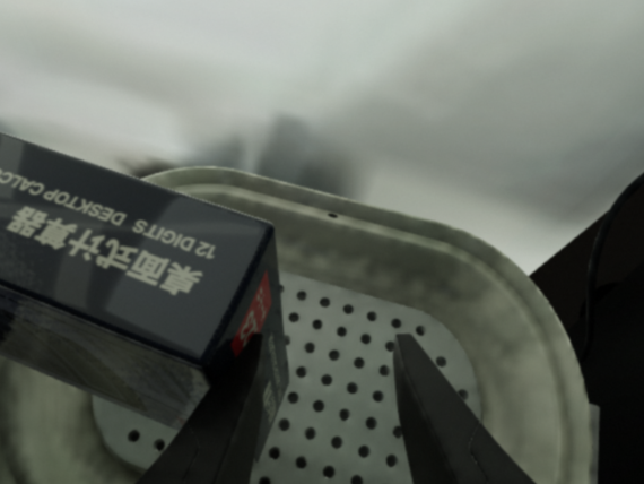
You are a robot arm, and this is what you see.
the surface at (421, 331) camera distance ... 32.4 cm
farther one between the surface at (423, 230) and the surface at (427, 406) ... the surface at (423, 230)
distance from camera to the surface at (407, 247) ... 31.6 cm
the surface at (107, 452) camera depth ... 28.6 cm
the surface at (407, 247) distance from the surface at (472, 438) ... 21.7 cm
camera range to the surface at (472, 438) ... 10.3 cm
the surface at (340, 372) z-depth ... 30.6 cm
